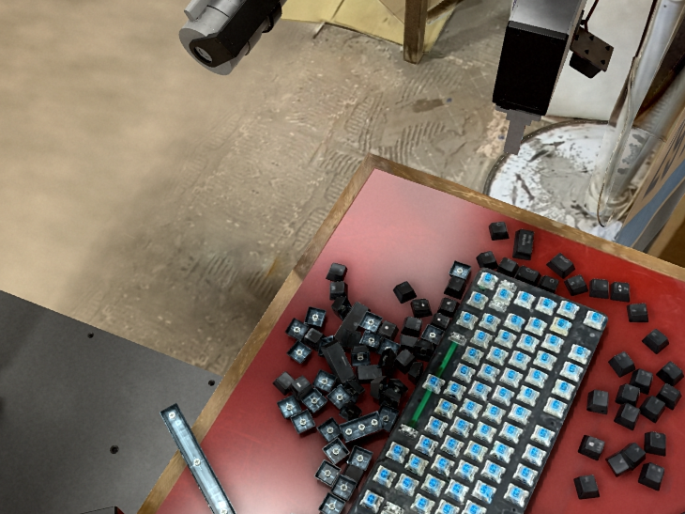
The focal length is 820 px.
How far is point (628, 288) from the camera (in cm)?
78.1
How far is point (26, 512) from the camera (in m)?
1.124
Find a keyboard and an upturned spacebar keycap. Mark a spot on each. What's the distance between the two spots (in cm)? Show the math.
Keyboard: at (469, 442), depth ~ 70.8 cm
Upturned spacebar keycap: at (176, 420), depth ~ 75.4 cm
Difference in the image plane ~ 25.8 cm
Depth difference = 75.4 - 70.8 = 4.6 cm
Distance = sqrt(difference in the image plane**2 + depth difference**2) = sqrt(25.8**2 + 4.6**2) = 26.2 cm
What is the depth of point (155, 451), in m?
1.155
